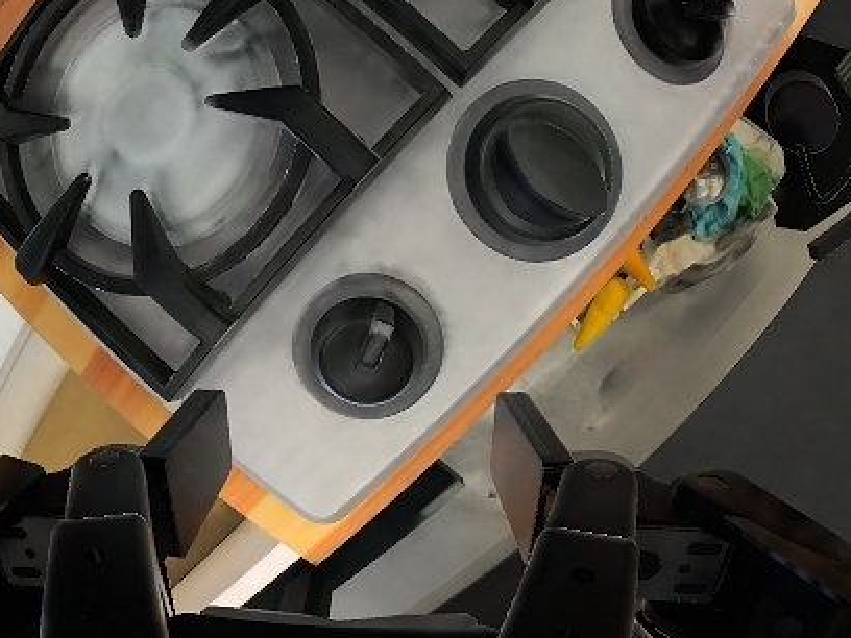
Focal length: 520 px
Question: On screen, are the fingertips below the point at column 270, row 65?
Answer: Yep.

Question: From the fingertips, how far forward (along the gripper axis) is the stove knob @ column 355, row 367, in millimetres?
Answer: 32 millimetres more.

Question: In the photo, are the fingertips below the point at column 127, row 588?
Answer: Nope.

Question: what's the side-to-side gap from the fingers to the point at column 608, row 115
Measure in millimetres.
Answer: 80 millimetres to the right to line up with the point at column 608, row 115.

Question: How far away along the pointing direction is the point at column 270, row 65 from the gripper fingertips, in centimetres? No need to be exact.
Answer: 5 centimetres ahead.

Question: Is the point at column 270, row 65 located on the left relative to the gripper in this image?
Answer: yep

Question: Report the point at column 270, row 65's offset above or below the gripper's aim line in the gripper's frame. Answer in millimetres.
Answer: The gripper's vertical error to the point at column 270, row 65, expressed in its own frame, is 96 millimetres up.

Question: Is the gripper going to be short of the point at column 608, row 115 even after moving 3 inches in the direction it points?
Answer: nope

